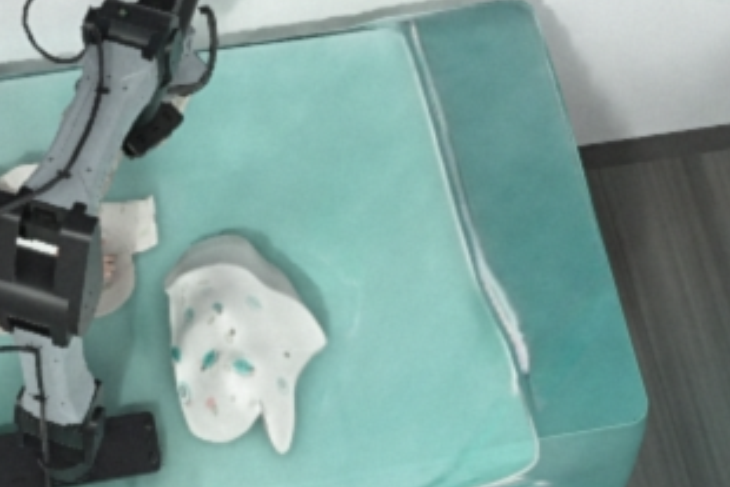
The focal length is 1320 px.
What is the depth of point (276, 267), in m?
1.568
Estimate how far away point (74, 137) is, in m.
1.115
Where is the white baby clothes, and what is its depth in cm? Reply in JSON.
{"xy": [222, 368], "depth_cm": 145.5}
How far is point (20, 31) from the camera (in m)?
1.682
